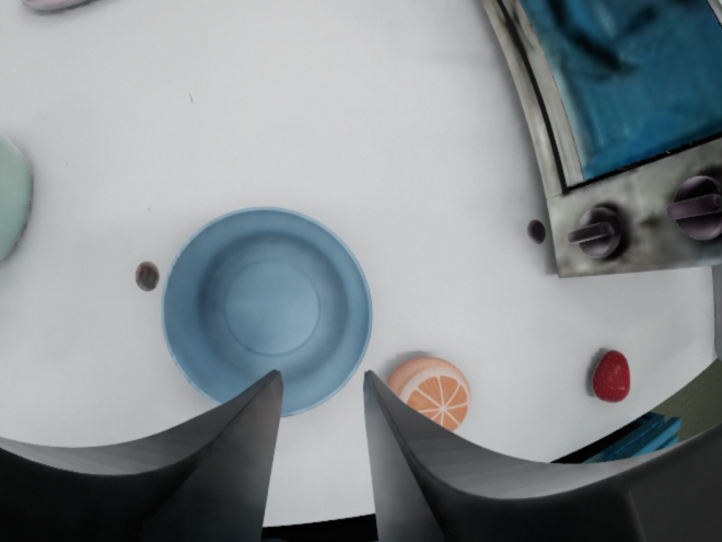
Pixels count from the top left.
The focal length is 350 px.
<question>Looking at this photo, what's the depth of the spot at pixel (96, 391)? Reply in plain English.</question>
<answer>Around 0.193 m.</answer>
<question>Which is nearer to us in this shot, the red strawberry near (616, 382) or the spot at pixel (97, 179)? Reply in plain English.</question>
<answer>The spot at pixel (97, 179) is nearer the lens.</answer>
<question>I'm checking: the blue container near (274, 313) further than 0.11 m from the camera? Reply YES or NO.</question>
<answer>YES</answer>
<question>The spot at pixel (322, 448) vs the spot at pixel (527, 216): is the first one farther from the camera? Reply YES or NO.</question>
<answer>NO</answer>
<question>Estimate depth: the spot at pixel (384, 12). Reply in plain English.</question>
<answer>It's about 0.252 m away.</answer>
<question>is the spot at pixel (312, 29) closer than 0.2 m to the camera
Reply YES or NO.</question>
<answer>NO</answer>
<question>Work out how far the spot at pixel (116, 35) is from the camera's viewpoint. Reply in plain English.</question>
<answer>It's about 0.206 m away.</answer>
